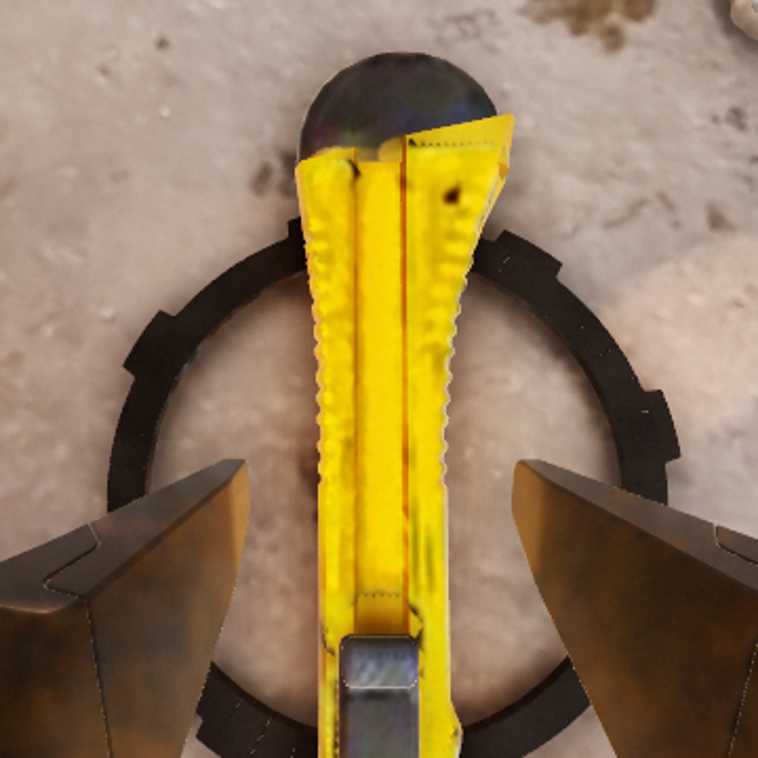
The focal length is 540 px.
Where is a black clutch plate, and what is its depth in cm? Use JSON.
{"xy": [535, 291], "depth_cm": 11.4}
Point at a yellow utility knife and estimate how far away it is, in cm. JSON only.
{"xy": [394, 142], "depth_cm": 10.4}
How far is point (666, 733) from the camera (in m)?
0.058
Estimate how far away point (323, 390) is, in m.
0.101
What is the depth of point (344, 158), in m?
0.103
